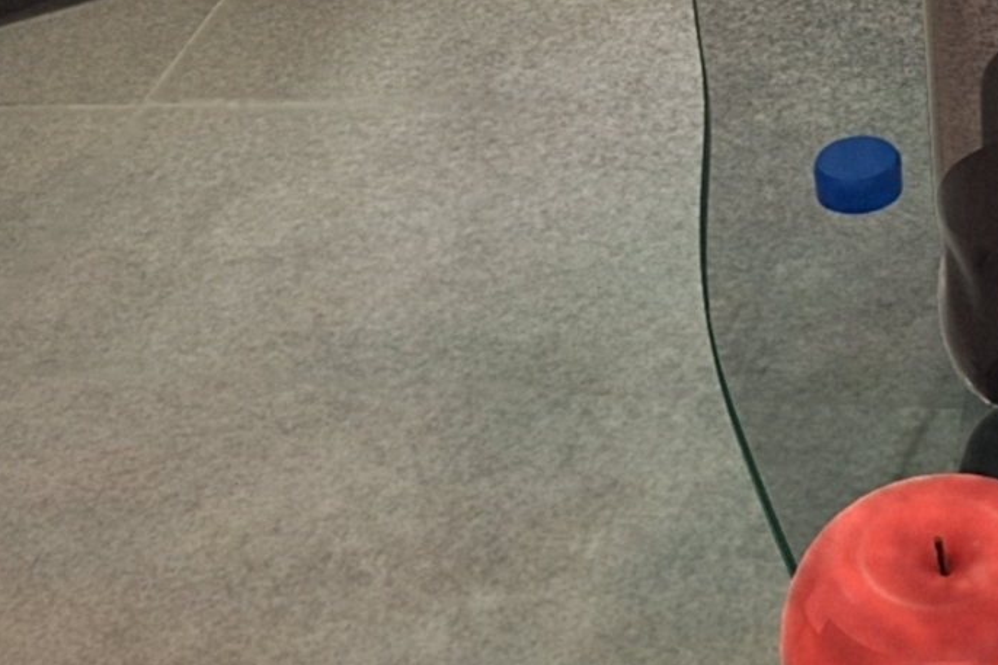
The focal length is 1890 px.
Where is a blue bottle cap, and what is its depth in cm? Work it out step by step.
Position in the image: (870, 184)
Edge pixels: (813, 174), (901, 174)
Span in the image = 901 - 813 = 88 px
Physical span ≈ 3.0 cm
Distance = focal length × physical span / span in the image = 1890 × 3.0 / 88 = 64.4 cm
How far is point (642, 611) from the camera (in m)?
1.062
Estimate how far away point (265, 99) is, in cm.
154.4
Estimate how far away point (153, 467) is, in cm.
121.5
